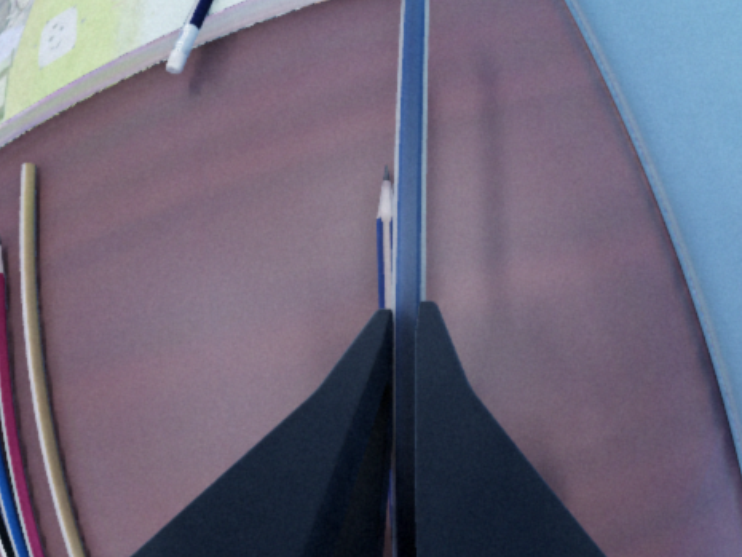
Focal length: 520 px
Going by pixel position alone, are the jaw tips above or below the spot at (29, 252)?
Below
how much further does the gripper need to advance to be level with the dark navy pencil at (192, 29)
0.103m
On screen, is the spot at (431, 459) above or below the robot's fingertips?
Below
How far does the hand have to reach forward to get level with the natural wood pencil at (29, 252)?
0.054m
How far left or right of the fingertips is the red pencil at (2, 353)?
0.172m left
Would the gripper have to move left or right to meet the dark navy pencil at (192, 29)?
Left
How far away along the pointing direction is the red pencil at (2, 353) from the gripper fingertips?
0.022m
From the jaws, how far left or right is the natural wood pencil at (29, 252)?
0.160m left
